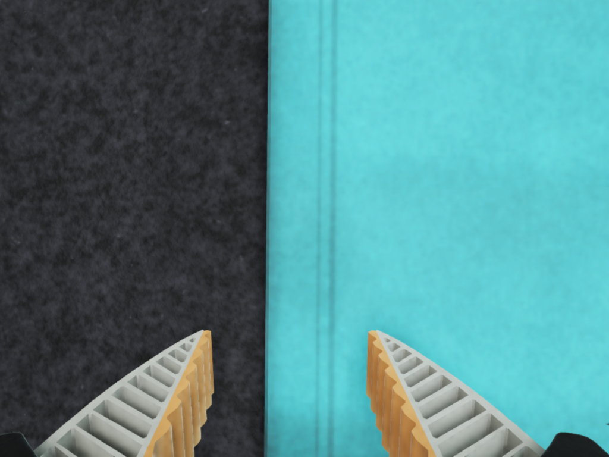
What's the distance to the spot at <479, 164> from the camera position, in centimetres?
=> About 10.4 cm.
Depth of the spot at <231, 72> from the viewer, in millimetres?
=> About 114 mm.
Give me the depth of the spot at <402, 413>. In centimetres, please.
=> About 6.0 cm.
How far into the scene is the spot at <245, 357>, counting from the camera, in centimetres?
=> About 11.3 cm.
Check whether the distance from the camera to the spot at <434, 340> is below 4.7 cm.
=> No.
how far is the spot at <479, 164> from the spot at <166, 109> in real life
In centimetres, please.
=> About 9.1 cm.
